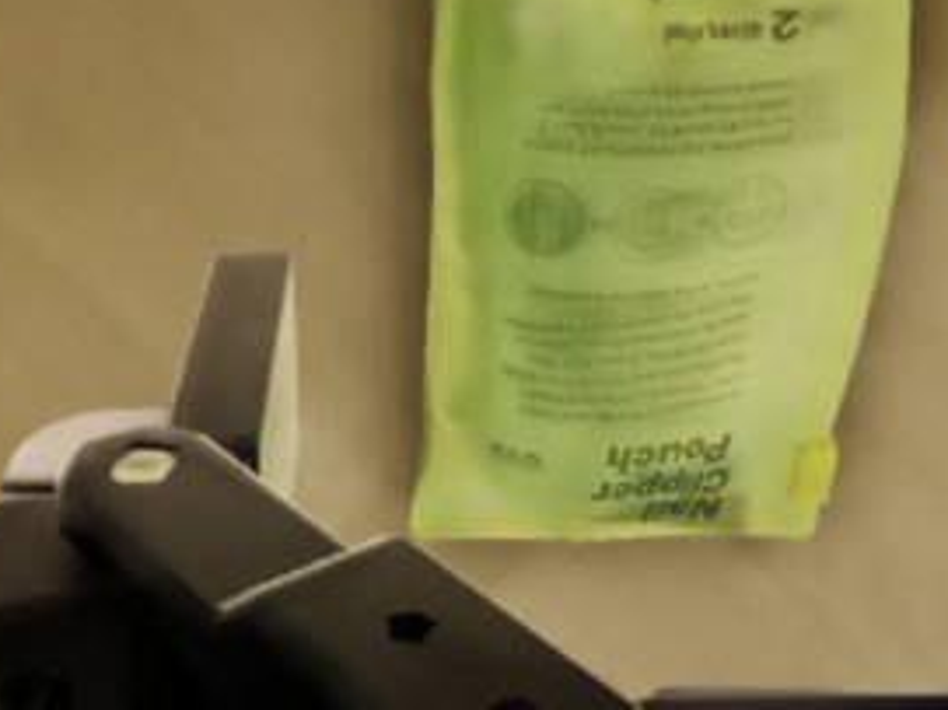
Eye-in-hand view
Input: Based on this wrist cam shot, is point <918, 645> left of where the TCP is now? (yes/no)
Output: no
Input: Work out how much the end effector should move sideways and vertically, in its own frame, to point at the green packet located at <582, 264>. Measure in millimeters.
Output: 9 millimeters to the left / 12 millimeters down
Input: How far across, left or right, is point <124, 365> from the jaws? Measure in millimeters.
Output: 73 millimeters to the left
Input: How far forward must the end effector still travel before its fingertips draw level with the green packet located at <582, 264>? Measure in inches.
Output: around 1.5 inches
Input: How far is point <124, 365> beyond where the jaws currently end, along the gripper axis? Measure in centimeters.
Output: around 6.1 centimeters
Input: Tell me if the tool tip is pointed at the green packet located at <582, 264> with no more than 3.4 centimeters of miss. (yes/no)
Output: yes
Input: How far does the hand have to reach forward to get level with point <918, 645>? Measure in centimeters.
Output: around 6.4 centimeters
